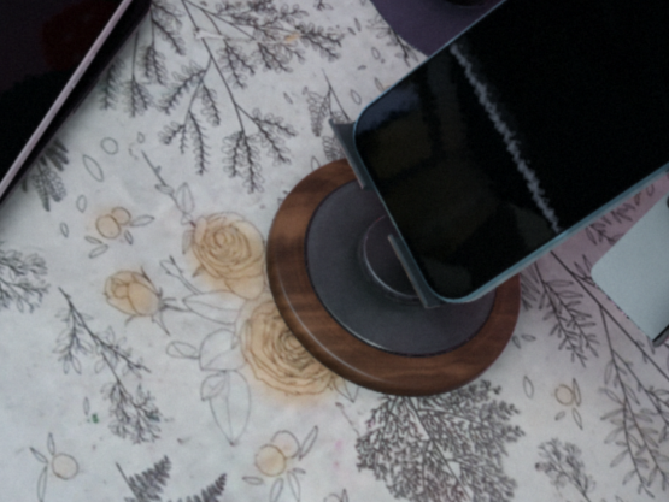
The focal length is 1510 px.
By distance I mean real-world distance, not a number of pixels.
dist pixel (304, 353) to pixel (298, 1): 15.0 centimetres
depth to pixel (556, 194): 44.6 centimetres
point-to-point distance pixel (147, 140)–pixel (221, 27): 6.1 centimetres
